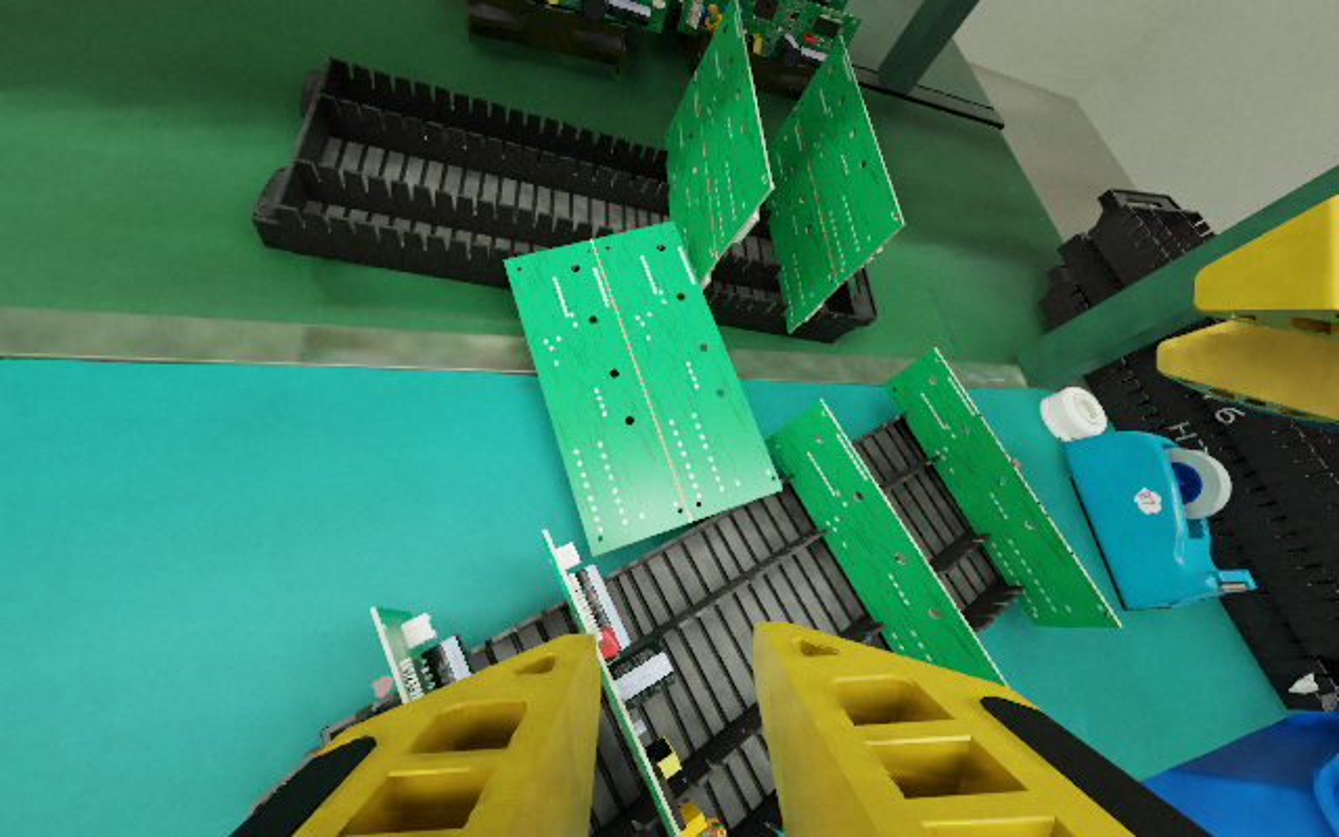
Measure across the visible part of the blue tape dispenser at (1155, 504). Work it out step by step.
True size ≈ 13.5 cm
Edge pixels: (1137, 431), (1181, 604)
Size in pixels = √((1181 - 1137)² + (604 - 431)²) = 179 px
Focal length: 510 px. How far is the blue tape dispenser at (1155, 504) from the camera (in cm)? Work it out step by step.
Distance = focal length × true size / size in pixels = 510 × 13.5 / 179 = 38.5 cm
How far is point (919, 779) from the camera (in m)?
0.055
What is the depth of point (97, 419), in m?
0.241
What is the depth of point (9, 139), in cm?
29.0
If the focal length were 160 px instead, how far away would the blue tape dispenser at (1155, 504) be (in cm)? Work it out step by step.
Distance = focal length × true size / size in pixels = 160 × 13.5 / 179 = 12.1 cm
